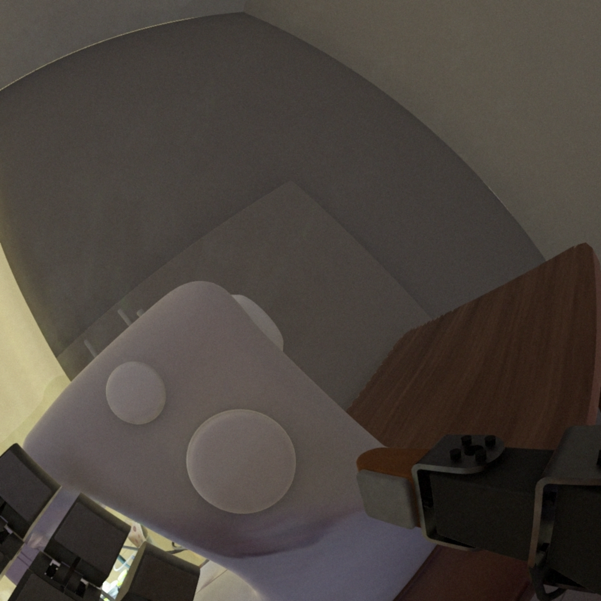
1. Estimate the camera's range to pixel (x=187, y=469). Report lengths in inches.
5.7 inches.
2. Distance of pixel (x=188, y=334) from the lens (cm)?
16.9 centimeters.
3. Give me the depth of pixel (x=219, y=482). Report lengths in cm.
14.1 centimeters.
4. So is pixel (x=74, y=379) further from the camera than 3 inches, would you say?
Yes.
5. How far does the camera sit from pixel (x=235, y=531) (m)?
0.139 meters.
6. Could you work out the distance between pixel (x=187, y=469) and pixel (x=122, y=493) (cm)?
4.4 centimeters.
